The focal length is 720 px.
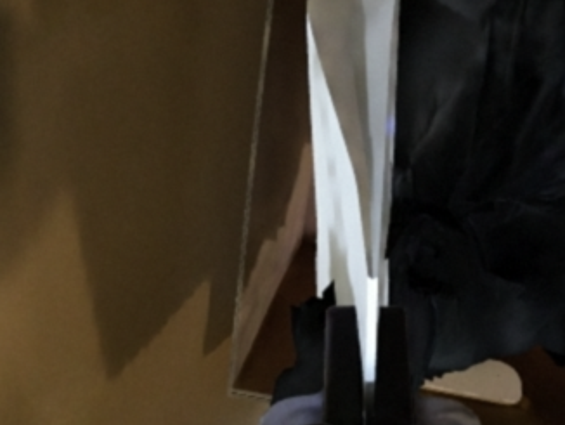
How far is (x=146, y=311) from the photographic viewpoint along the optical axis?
47.0 cm

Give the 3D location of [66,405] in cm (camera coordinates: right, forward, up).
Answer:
(-11.7, 43.3, -10.4)

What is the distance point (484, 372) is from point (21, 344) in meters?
0.327

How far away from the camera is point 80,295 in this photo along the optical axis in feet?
1.347

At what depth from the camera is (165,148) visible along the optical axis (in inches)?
17.02

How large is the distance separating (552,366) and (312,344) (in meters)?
0.435

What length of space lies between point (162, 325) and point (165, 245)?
0.059 meters

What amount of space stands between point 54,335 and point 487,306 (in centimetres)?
22.4

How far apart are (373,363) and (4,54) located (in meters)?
0.245

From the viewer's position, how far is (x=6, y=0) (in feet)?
1.007

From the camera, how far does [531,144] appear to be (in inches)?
12.80

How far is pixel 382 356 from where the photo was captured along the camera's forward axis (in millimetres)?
148

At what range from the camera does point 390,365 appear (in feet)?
0.478

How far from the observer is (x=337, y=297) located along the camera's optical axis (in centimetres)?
21.1

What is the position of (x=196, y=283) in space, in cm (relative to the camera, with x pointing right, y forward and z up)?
(-5.7, 51.7, -4.7)

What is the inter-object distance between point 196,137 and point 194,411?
229 mm

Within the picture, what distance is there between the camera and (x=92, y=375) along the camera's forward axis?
0.444 metres

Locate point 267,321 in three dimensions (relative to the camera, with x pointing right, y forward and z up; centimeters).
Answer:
(-1.0, 60.6, -8.6)
